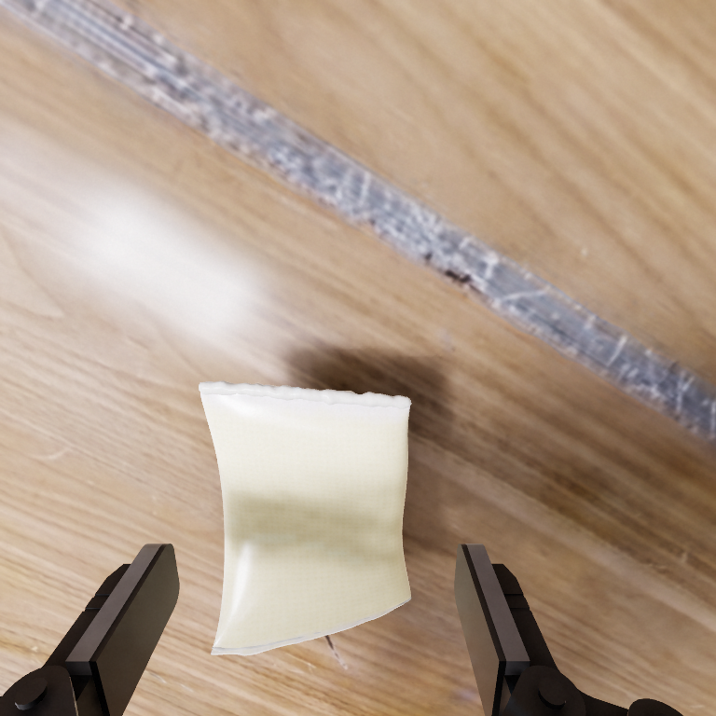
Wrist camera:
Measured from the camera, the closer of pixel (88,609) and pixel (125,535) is pixel (88,609).
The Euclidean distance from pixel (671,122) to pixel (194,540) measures 27 cm.
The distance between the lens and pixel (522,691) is 8 cm.
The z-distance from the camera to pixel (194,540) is 20 cm.
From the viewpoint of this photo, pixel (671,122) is 15 cm away.
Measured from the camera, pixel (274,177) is 16 cm away.
